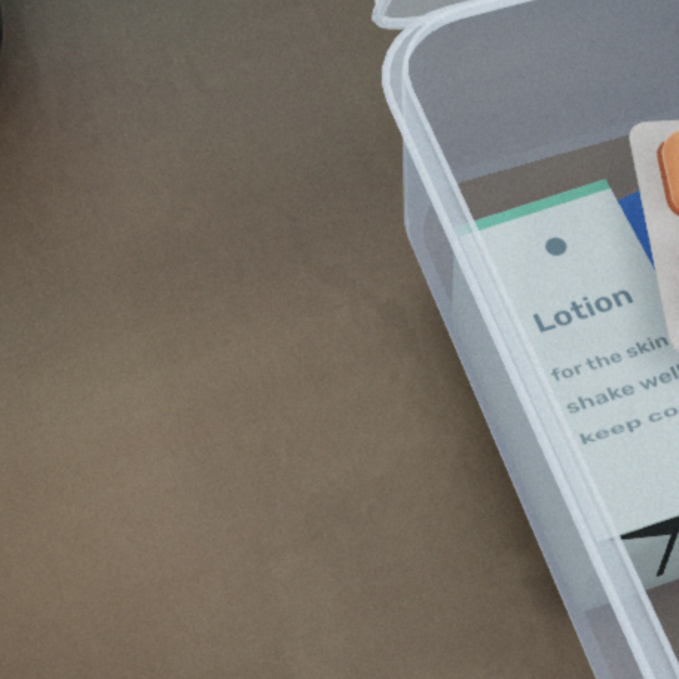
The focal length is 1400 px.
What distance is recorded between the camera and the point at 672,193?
0.231m

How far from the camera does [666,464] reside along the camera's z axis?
0.218 meters

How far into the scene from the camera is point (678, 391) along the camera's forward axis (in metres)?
0.224

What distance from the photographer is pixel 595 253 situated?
239 mm
